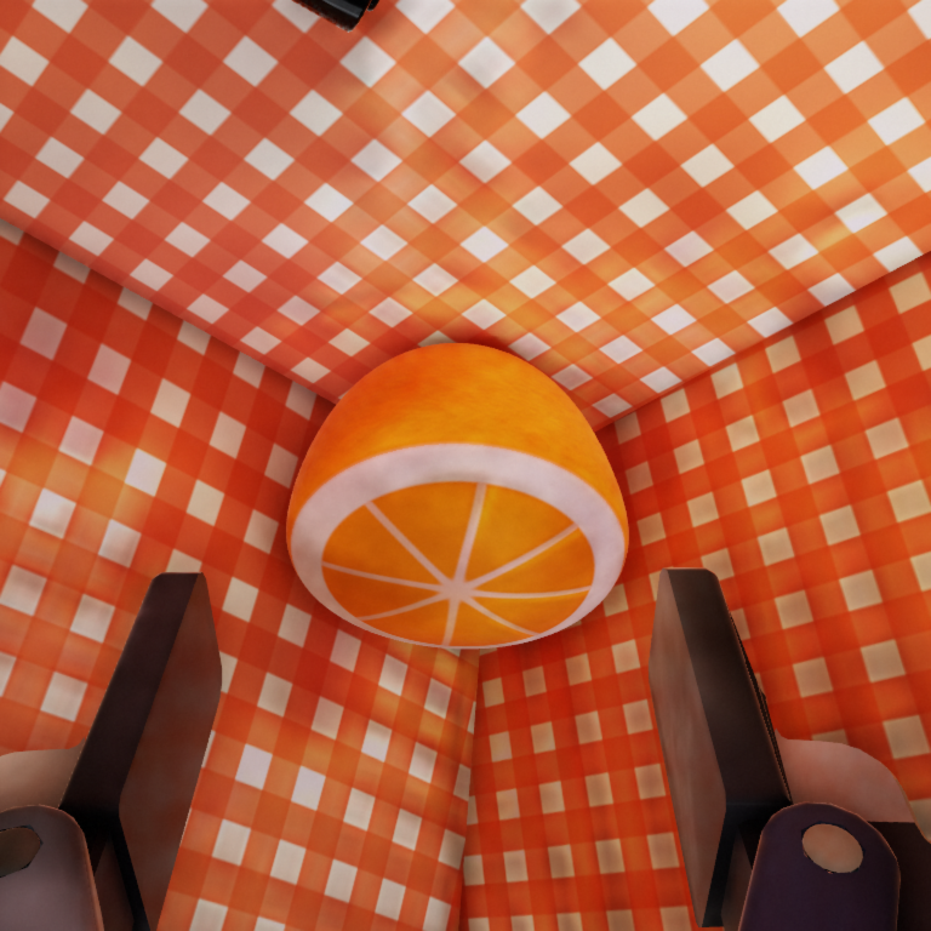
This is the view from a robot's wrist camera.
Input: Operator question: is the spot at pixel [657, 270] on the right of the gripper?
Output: yes
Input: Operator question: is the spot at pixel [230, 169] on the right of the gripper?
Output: no
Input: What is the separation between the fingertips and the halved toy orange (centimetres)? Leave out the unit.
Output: 1.2
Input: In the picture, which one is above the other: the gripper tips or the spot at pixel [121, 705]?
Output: the gripper tips
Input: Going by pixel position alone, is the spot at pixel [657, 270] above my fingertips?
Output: yes
